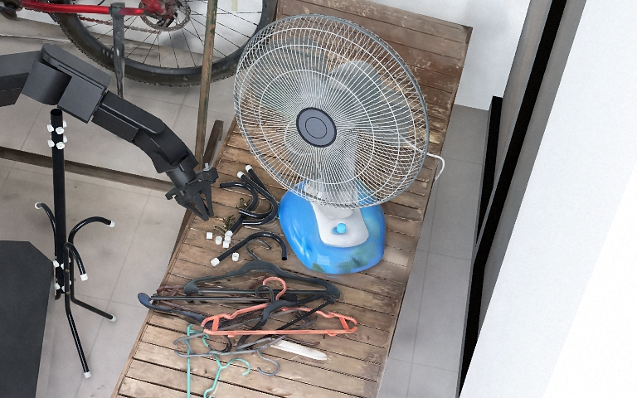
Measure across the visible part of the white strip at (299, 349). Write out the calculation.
Real size ≈ 11.5 cm
Endpoints: (275, 343), (327, 357)
Apparent size = √((327 − 275)² + (357 − 343)²) = 54 px
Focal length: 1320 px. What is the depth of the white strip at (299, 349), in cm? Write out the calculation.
Depth = focal length × real size ÷ apparent size = 1320 × 11.5 ÷ 54 = 281.1 cm
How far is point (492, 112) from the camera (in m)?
3.876
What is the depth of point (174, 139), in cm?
295.8
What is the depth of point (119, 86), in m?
3.669
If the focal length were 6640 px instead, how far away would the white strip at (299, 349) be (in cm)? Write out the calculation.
Depth = focal length × real size ÷ apparent size = 6640 × 11.5 ÷ 54 = 1414.1 cm
